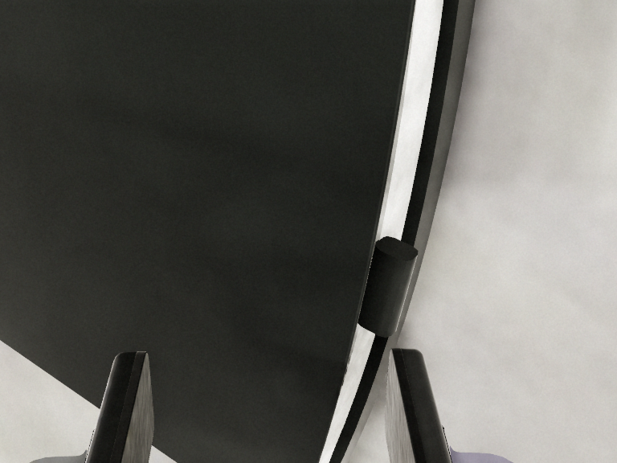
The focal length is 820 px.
Estimate depth: point (539, 419). Roughly is fine.
=> 18 cm
Depth check: which is nearer the camera, point (16, 304) or point (120, 362)?
=> point (120, 362)
distance camera point (210, 108)
Roughly is fine.
=> 16 cm
Tell me the distance from the viewpoint to point (422, 217). Roughly is fine.
=> 17 cm
Depth reading at point (582, 307)? Roughly is fine.
=> 16 cm
Could you estimate how far point (213, 241) is from the camera? Roughly is fine.
=> 18 cm
